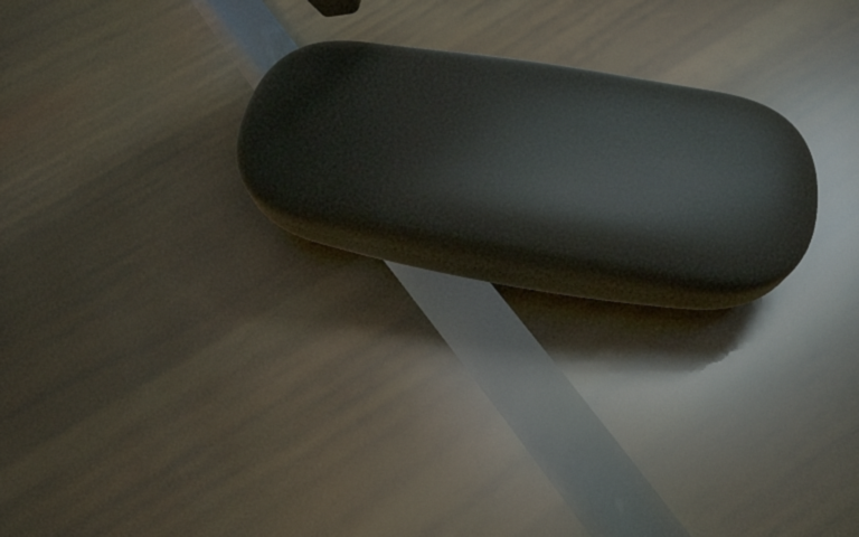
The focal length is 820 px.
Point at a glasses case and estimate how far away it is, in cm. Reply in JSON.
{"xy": [650, 233], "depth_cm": 20.8}
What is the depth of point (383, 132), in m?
0.224
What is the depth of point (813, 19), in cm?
27.5
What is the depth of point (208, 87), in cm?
28.2
